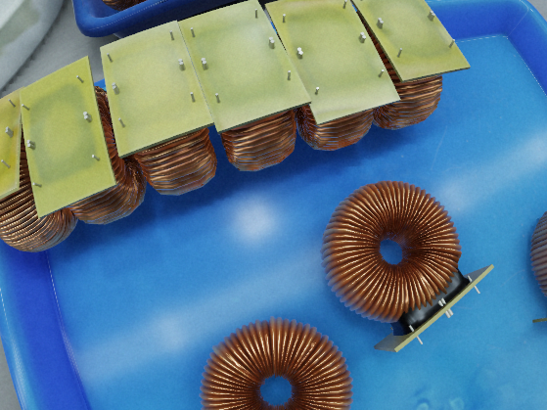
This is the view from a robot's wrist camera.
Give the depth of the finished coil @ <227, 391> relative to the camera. 0.112m.
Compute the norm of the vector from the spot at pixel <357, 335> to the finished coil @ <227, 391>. 0.059m.
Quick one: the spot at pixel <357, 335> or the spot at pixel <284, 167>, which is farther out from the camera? The spot at pixel <284, 167>.
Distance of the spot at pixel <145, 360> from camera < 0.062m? No.
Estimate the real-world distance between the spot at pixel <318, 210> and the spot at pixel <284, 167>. 0.025m.
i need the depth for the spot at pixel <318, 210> 0.158m.
